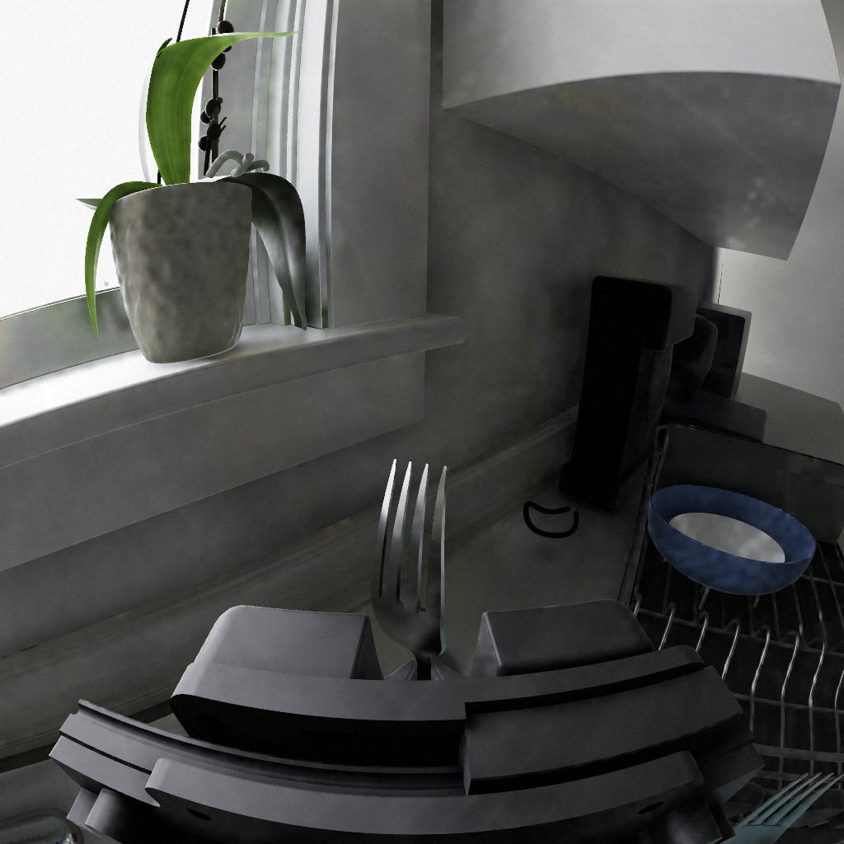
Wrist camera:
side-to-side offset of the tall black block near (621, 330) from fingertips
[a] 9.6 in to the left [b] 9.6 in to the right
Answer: [b]
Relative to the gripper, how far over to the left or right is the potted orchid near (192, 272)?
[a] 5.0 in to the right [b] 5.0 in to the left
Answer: [b]
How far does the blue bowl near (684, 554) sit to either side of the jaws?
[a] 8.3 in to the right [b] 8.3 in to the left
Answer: [a]
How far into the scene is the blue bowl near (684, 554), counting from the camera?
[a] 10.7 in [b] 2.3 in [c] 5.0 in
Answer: [a]
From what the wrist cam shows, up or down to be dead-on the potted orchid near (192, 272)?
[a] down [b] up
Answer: [b]
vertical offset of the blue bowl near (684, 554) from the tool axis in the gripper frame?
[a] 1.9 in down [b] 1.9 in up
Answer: [a]
